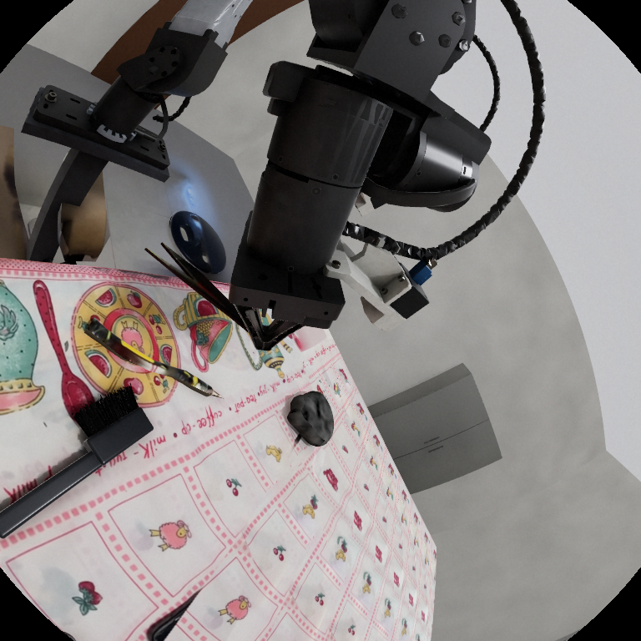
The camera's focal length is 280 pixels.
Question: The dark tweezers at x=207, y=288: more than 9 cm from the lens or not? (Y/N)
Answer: Y

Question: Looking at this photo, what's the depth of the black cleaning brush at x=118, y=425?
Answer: 13.1 cm

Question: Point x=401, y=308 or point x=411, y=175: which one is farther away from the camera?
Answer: Point x=401, y=308

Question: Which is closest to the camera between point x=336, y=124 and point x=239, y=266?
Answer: Point x=336, y=124

